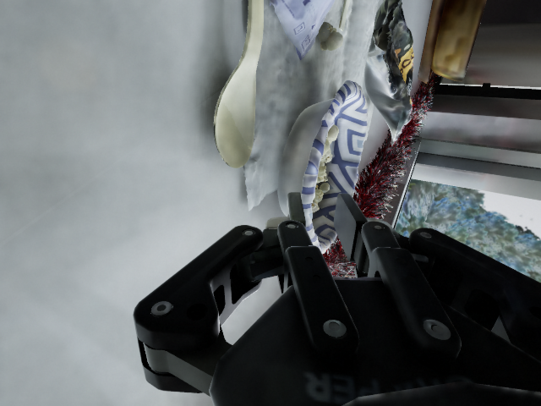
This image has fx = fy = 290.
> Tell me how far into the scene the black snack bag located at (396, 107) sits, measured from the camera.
approx. 15.2 inches
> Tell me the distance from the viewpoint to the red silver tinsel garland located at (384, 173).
approx. 21.3 inches
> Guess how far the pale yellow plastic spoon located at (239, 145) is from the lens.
approx. 6.3 inches
